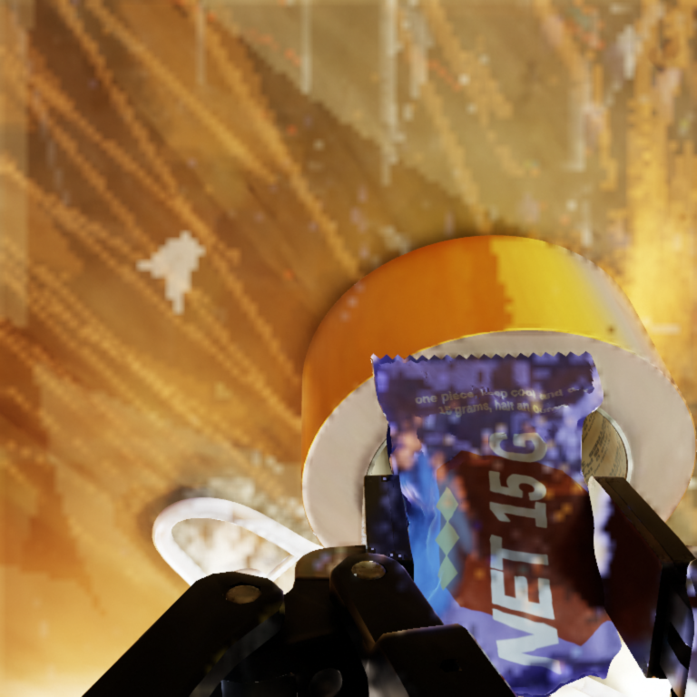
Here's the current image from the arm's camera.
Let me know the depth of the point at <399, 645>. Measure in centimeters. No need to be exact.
About 10 cm from the camera.
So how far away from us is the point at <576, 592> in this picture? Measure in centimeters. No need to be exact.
Depth: 15 cm.
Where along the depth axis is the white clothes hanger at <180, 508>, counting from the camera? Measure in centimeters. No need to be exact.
Looks like 31 cm.
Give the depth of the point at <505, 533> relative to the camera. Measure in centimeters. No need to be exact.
Estimated at 15 cm.
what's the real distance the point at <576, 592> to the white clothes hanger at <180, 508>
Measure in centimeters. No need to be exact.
Roughly 19 cm in a straight line.
